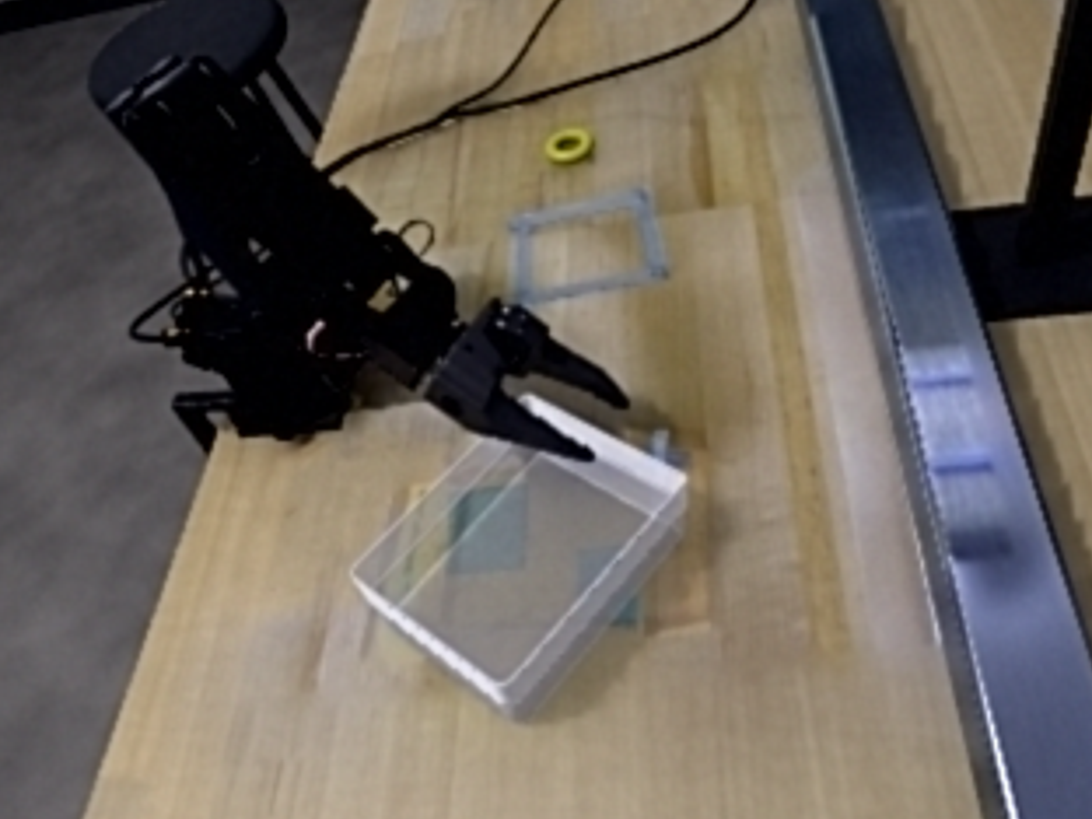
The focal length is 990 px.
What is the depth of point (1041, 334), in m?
0.584
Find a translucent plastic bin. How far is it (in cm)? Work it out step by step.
Pixel: (533, 561)
Edges: (430, 657), (612, 437)
Apparent size = sqrt((612 - 430)^2 + (657 - 437)^2) = 286 px
Physical size ≈ 15.9 cm
Distance = focal length * physical size / apparent size = 990 * 15.9 / 286 = 55.0 cm
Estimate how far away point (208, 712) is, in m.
0.571
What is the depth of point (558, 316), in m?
0.697
